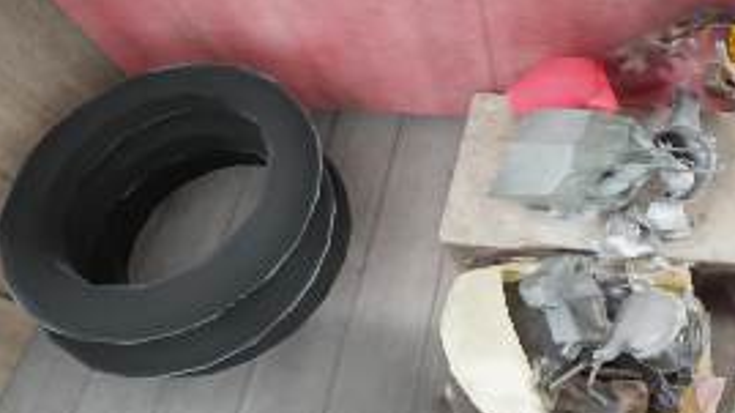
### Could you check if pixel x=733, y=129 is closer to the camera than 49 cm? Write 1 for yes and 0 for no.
0

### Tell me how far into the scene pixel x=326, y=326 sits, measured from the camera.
116.0 cm.

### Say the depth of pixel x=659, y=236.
89.7 cm.

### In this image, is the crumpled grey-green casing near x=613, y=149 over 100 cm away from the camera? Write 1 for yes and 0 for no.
0

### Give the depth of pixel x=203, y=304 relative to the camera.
98.1 cm.

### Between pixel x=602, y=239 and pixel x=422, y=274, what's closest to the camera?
Pixel x=602, y=239.

